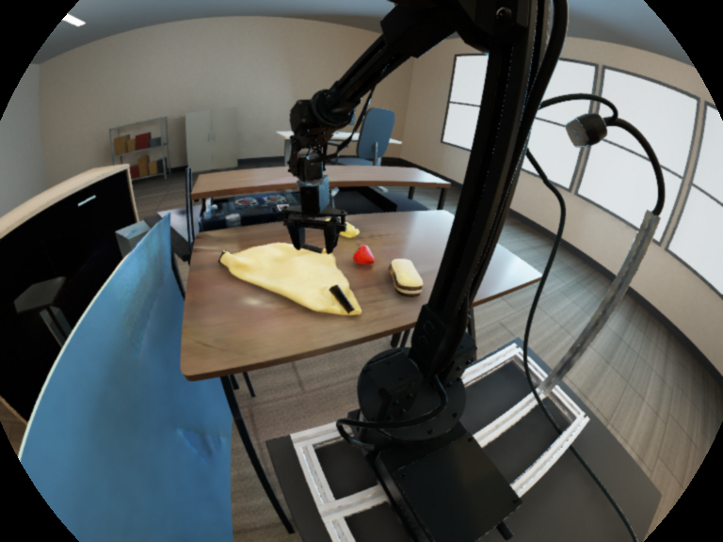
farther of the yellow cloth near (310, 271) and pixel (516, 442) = yellow cloth near (310, 271)
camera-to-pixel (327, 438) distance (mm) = 259
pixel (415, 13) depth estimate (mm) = 103
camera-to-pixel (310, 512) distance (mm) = 196
